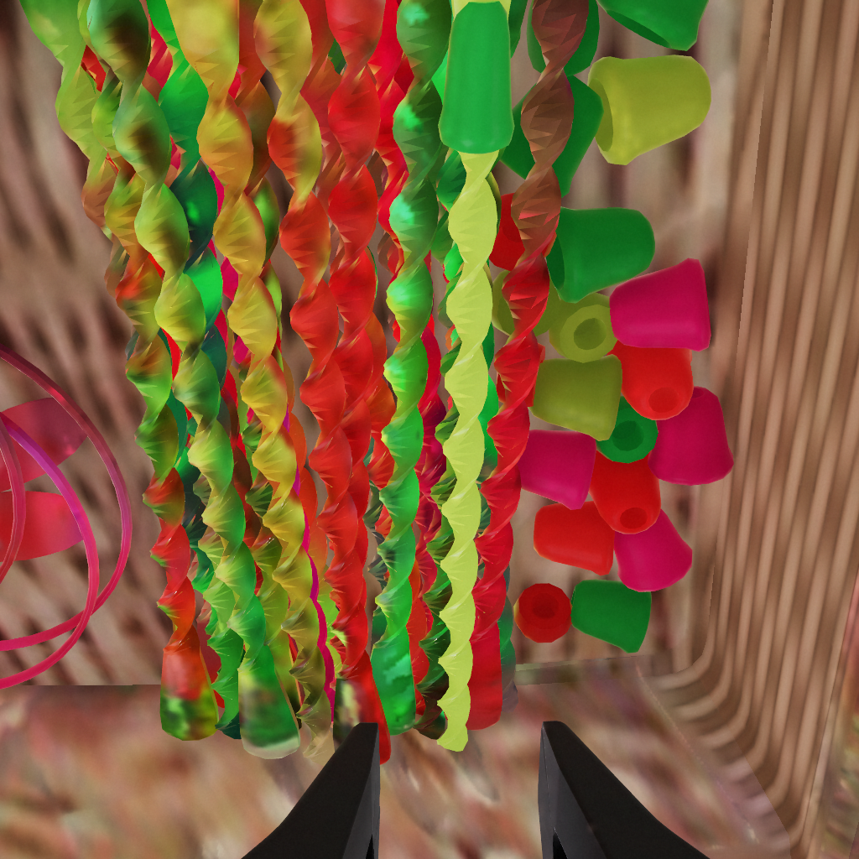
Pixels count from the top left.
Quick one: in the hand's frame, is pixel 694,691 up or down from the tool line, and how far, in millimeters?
down: 103mm
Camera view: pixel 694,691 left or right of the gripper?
right
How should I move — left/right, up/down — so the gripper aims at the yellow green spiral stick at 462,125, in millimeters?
right: 2mm; up: 80mm
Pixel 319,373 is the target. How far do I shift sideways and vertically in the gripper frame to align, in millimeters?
left: 28mm; up: 27mm
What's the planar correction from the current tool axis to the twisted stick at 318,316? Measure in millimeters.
left: 28mm; up: 40mm
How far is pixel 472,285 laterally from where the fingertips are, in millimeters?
right: 5mm
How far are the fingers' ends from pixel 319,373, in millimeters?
98mm
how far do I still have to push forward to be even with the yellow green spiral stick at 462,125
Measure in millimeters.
72mm
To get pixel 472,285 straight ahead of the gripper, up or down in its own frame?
up
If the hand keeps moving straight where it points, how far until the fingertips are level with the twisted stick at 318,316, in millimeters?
90mm
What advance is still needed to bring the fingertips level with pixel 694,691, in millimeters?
148mm
